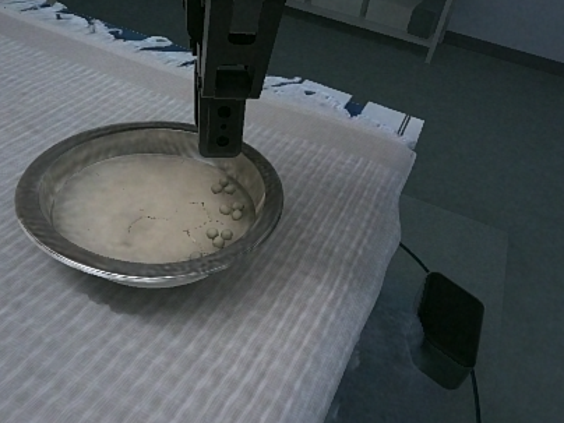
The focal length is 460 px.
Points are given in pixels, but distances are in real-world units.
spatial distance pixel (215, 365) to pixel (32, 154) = 0.206 metres
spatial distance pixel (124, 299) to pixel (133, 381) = 0.047 metres
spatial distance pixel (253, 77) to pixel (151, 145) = 0.133 metres
